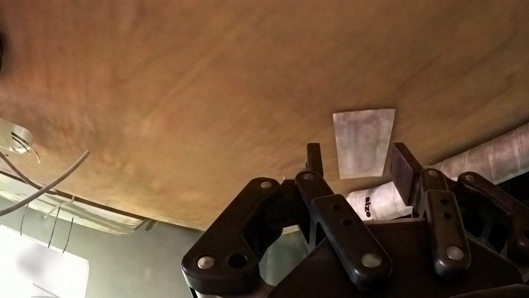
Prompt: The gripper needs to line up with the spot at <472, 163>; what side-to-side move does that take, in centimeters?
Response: Just about 9 cm right.

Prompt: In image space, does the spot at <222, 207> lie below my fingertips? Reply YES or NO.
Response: YES.

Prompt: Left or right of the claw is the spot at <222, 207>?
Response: Left, judging by the image.

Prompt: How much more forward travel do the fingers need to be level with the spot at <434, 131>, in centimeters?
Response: About 1 cm, forward only.

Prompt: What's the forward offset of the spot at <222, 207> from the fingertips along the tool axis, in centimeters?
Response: 11 cm or so.

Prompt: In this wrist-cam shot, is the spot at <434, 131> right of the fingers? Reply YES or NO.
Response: YES.

